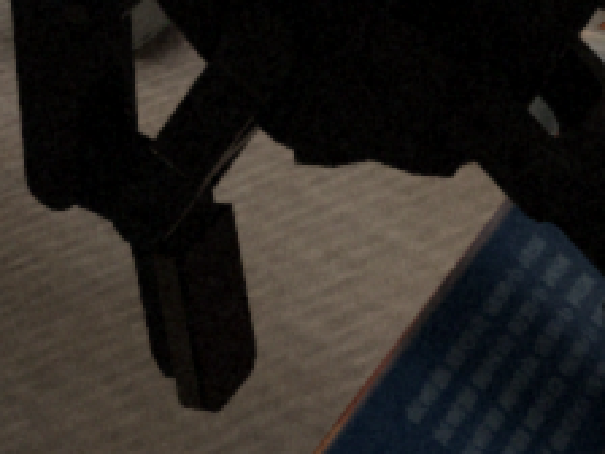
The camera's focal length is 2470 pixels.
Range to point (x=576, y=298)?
474 millimetres
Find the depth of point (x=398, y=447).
424 millimetres
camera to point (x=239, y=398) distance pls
604 millimetres
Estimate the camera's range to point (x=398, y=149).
440 millimetres
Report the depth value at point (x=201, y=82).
444 millimetres
